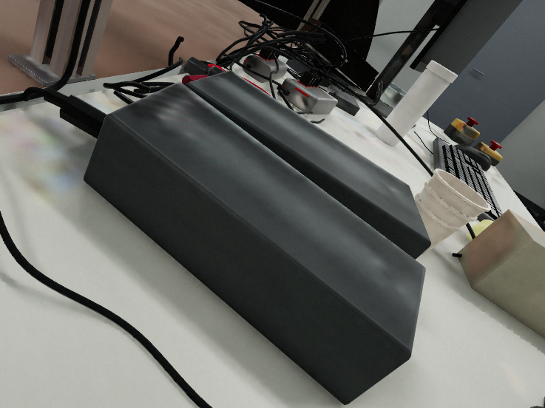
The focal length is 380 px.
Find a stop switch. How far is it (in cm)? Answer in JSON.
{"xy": [457, 126], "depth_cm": 125.6}
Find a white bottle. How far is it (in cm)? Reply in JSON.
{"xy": [438, 75], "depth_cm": 70.0}
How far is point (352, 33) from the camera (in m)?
1.394
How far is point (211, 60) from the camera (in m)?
0.629
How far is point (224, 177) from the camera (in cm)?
24.4
